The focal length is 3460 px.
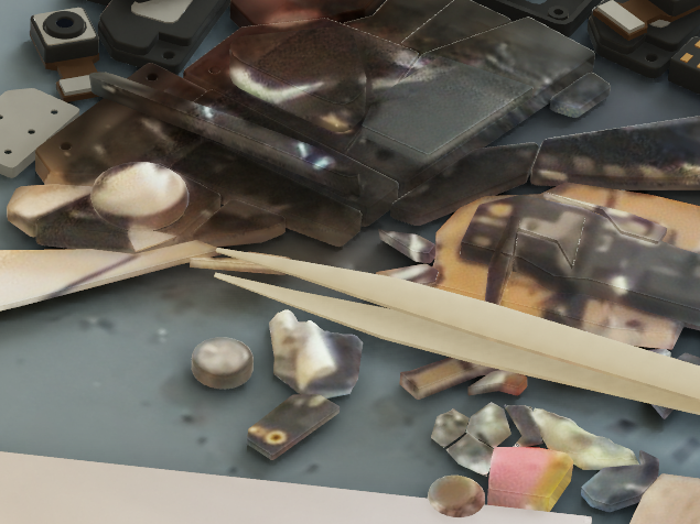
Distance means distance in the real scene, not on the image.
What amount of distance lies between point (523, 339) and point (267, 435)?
1.50 inches

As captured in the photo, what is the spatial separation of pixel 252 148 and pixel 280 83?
14 mm

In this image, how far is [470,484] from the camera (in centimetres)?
47.1

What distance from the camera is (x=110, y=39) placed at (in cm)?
54.1

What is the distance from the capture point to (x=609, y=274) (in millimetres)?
501

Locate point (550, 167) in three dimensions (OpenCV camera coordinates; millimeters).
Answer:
(30, -14, 524)

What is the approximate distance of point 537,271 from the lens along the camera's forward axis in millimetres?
502

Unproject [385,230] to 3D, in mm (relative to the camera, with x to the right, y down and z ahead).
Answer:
(5, -5, 509)

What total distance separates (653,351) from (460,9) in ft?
0.269

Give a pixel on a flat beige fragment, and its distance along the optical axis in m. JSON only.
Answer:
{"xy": [660, 517], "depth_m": 0.468}

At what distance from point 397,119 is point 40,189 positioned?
5.6 cm

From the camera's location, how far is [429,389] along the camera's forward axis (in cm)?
48.7

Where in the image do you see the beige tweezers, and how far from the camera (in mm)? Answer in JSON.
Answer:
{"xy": [524, 349], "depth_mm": 480}

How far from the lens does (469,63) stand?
1.773ft

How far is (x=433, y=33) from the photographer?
54.6 cm

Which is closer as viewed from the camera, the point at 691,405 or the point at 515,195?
the point at 691,405

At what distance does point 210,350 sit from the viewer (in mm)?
488

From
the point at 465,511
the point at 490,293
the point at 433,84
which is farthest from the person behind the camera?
the point at 433,84

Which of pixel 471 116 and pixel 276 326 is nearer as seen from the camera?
pixel 276 326
